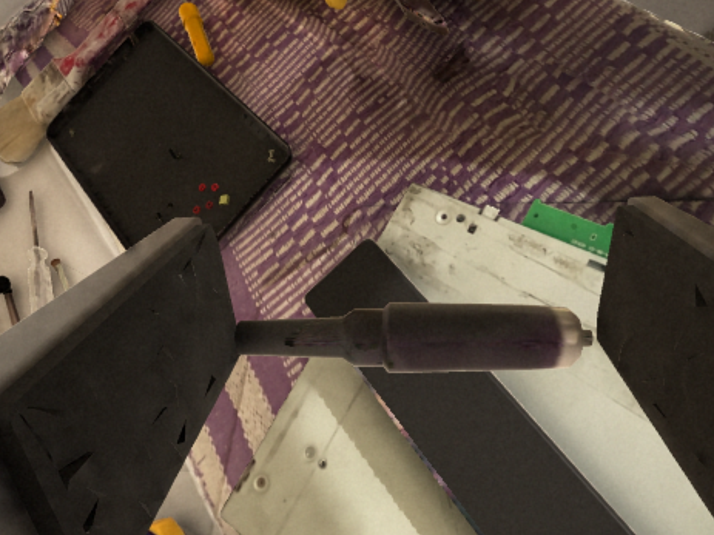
<question>How far does the yellow screwdriver at pixel (185, 13) lie from the point of view of this shot?</question>
<answer>about 374 millimeters</answer>
<question>How far does the camera sit from the dark cylinder at pixel (525, 330)?</question>
<answer>about 75 millimeters</answer>
<question>Would you say the spot at pixel (232, 426) or the wide paint stained brush at pixel (63, 74) is farther from the camera?</question>
<answer>the wide paint stained brush at pixel (63, 74)</answer>
<question>Tell me how far it is between the black tray at pixel (151, 70) and the clear screwdriver at pixel (36, 293).</question>
<answer>about 182 millimeters</answer>
<question>Given 200 millimeters, is the clear screwdriver at pixel (36, 293) nearer the camera than that?</question>
<answer>no</answer>
<question>Which is more close to camera, the spot at pixel (625, 70) or the black tray at pixel (151, 70)?</question>
<answer>the spot at pixel (625, 70)</answer>
<question>For this image, determine the depth of the spot at pixel (363, 202).</question>
<answer>about 278 millimeters</answer>
<question>Which is farther away in this picture, the spot at pixel (238, 54) or the spot at pixel (350, 432)?</question>
<answer>the spot at pixel (238, 54)</answer>
